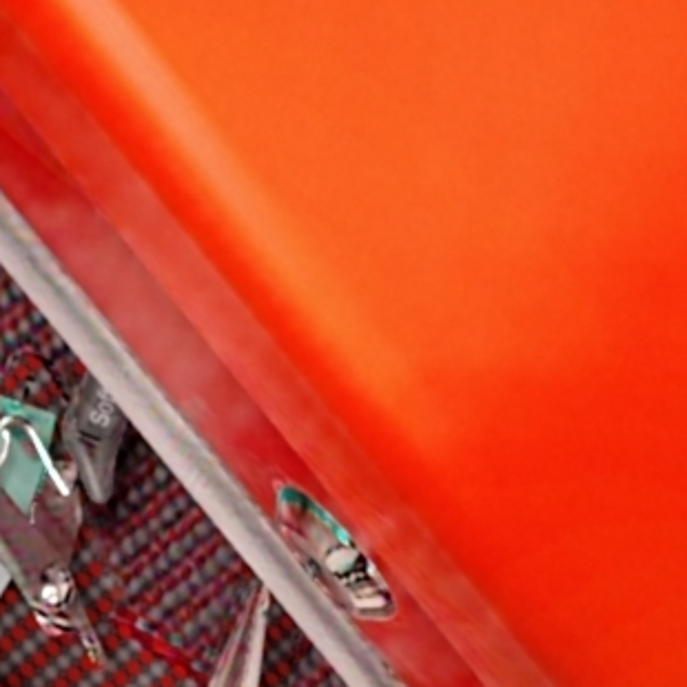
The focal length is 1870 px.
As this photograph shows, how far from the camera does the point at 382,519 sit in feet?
0.651

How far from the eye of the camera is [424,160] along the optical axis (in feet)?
0.604

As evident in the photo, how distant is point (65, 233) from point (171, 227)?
5.6 centimetres

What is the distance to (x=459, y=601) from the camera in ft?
0.640

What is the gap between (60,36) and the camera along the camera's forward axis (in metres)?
0.181

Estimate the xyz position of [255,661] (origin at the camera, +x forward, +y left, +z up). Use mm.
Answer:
(309, 15, -53)

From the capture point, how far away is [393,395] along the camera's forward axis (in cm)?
18.1

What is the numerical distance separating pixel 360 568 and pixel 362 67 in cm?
6.8

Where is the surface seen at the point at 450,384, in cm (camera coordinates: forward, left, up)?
(18.1, -1.0, -0.4)

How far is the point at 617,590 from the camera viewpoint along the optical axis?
182mm

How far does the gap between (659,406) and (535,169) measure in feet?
0.087

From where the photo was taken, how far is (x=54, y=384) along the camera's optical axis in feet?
1.094

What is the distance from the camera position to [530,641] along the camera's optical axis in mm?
185

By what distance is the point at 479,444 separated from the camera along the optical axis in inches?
7.14

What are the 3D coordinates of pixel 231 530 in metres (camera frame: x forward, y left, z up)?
(0.264, 0.016, -0.026)
